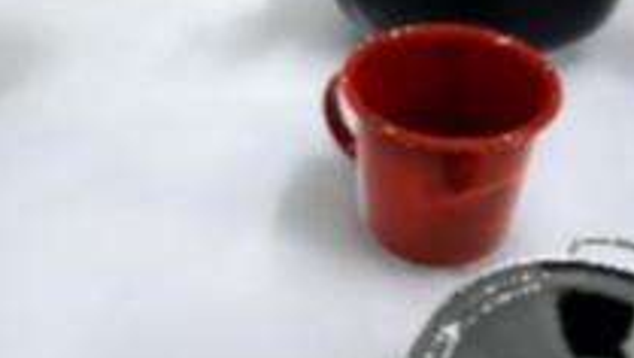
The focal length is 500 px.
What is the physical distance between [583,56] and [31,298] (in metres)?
0.374

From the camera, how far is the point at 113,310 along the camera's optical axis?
23.3 centimetres

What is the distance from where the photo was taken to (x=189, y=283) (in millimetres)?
239

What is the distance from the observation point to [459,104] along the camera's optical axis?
0.253 m

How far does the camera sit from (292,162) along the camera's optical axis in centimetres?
29.3

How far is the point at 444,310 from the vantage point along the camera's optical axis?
138 mm

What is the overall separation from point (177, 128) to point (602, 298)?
10.27 inches

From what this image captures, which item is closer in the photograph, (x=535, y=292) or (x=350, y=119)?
(x=535, y=292)

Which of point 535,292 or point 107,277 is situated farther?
point 107,277

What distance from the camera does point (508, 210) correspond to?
0.688 ft

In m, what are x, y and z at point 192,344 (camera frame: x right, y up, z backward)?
(-0.048, -0.067, -0.217)

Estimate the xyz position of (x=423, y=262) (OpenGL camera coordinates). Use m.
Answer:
(0.050, -0.037, -0.225)

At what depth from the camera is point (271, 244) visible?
0.823ft

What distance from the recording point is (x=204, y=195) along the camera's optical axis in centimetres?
28.0

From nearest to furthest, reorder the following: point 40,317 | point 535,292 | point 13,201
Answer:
point 535,292
point 40,317
point 13,201

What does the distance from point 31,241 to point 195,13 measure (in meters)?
0.252

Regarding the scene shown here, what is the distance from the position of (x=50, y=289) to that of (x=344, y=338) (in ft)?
0.442
